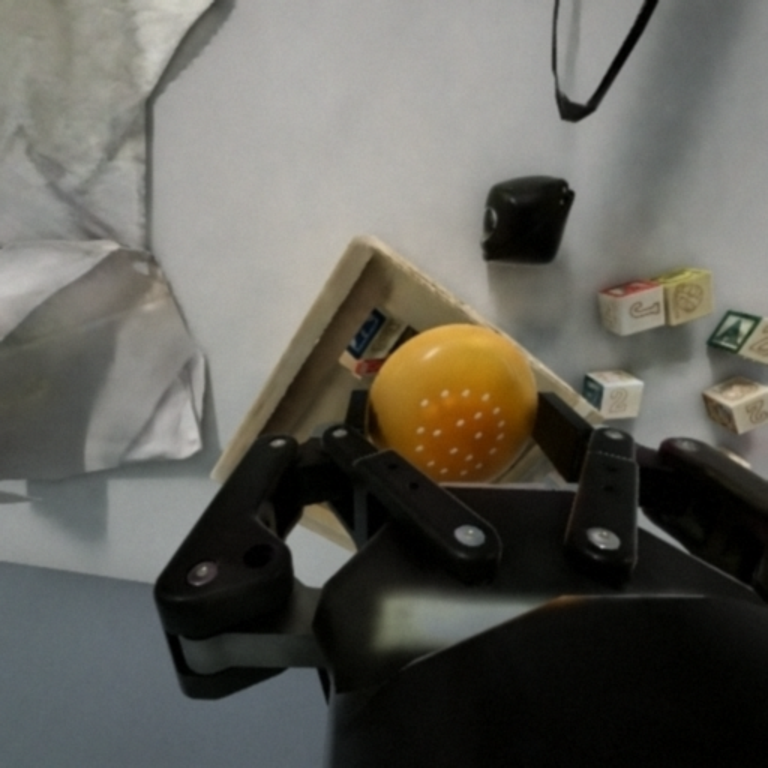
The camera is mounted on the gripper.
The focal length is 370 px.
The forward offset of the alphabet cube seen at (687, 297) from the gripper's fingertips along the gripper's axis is 0.11 m.
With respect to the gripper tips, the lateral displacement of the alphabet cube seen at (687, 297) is 0.18 m right.
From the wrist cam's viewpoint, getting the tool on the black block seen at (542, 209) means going up.
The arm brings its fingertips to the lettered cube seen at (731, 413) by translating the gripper 0.25 m right, 0.06 m down and 0.11 m forward.
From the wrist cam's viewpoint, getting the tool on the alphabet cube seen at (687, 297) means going up.
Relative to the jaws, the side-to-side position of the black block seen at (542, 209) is 0.07 m right.
